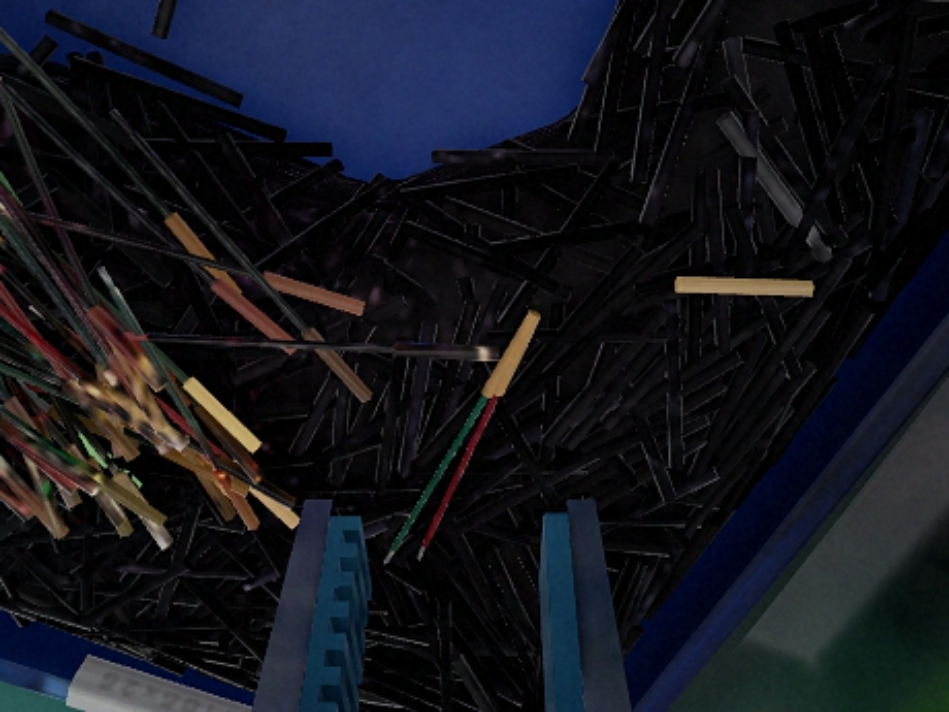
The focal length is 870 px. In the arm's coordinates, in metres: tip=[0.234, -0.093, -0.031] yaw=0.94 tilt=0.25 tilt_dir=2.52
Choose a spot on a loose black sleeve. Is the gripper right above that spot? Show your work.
Loose black sleeve: pixel (168, 11)
Going straight down, the gripper lands at: (457, 429)
Offset right in the picture ≈ -0.043 m
Offset up in the picture ≈ 0.060 m
Picture right, in the arm's axes = (cos(yaw), sin(yaw)) = (cos(0.94), sin(0.94)) = (0.590, 0.808)
Picture up, in the arm's axes = (-sin(yaw), cos(yaw)) = (-0.808, 0.590)
Move = offset right * picture right + offset up * picture up = -0.043 * (0.590, 0.808) + 0.060 * (-0.808, 0.590) = (-0.074, 0.001) m
New position = tip + move = (0.234, -0.093) + (-0.074, 0.001) = (0.160, -0.092) m
Distance to move = sqrt((-0.074)^2 + 0.001^2) = 0.074 m
Lined up (within 0.02 m)? 0.074 >= 0.02, so no
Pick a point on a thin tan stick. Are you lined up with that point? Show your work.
Thin tan stick: pixel (754, 289)
Going straight down, the gripper lands at: (457, 429)
Offset right in the picture ≈ 0.043 m
Offset up in the picture ≈ 0.025 m
Picture right, in the arm's axes = (cos(yaw), sin(yaw)) = (cos(0.94), sin(0.94)) = (0.590, 0.808)
Picture up, in the arm's axes = (-sin(yaw), cos(yaw)) = (-0.808, 0.590)
Move = offset right * picture right + offset up * picture up = 0.043 * (0.590, 0.808) + 0.025 * (-0.808, 0.590) = (0.005, 0.049) m
New position = tip + move = (0.234, -0.093) + (0.005, 0.049) = (0.239, -0.044) m
Distance to move = sqrt(0.005^2 + 0.049^2) = 0.049 m
Lined up (within 0.02 m)? 0.049 >= 0.02, so no
